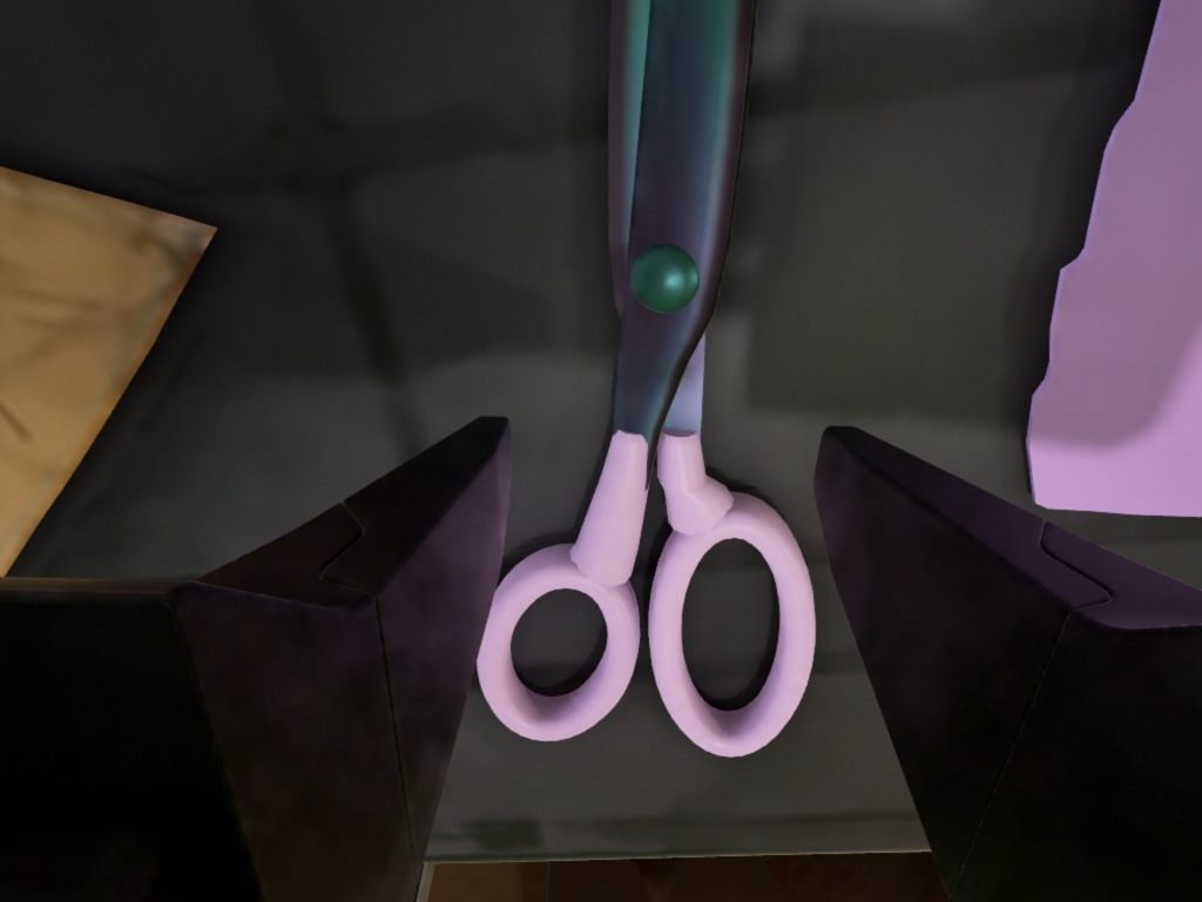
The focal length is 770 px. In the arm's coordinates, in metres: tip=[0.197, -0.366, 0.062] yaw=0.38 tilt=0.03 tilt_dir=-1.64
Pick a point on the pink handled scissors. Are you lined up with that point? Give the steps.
Pink handled scissors: at (695, 99)
Going straight down, the gripper lands at: (656, 383)
Gap right in the picture ≈ 0.003 m
Gap up in the picture ≈ 0.044 m
Picture right, in the arm's axes = (cos(yaw), sin(yaw)) = (cos(0.38), sin(0.38)) = (0.929, 0.371)
Picture up, in the arm's axes = (-sin(yaw), cos(yaw)) = (-0.371, 0.929)
Move = gap right · picture right + gap up · picture up = 0.003 · (0.929, 0.371) + 0.044 · (-0.371, 0.929) = (-0.014, 0.042) m
New position = tip + move = (0.197, -0.366) + (-0.014, 0.042) = (0.183, -0.324) m
Distance to move = √((-0.014)² + 0.042²) = 0.044 m
Lined up (within 0.02 m)? 0.044 ≥ 0.02, so no
